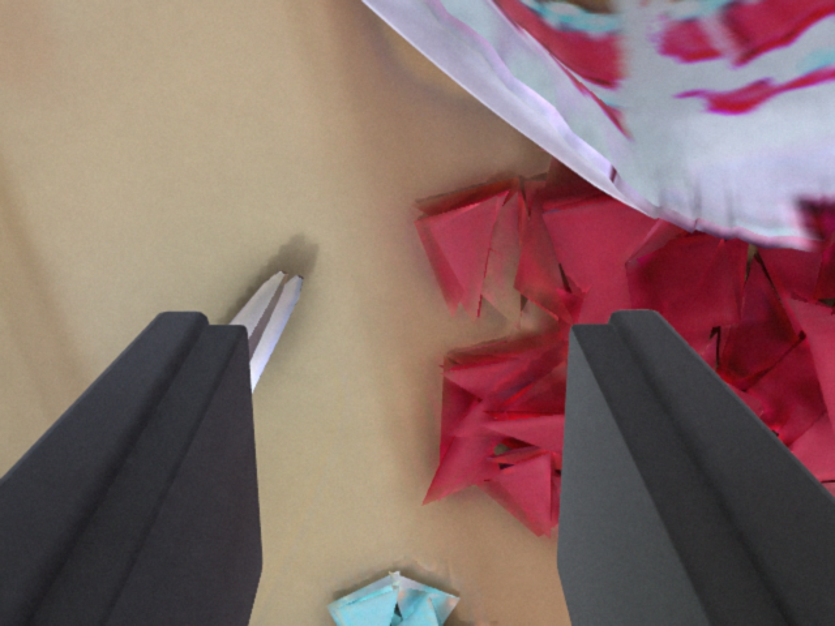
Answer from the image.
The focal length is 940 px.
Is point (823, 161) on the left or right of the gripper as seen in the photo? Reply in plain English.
For alignment with point (823, 161), the direction of travel is right.
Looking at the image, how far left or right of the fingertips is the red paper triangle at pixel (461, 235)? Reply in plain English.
The arm's lateral step to align the jaws with the red paper triangle at pixel (461, 235) is 9 mm to the right.
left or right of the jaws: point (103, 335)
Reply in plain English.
Relative to my fingers, point (103, 335) is on my left.
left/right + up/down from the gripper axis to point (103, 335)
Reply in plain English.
The alignment correction needed for point (103, 335) in the gripper frame is 59 mm to the left and 29 mm down.
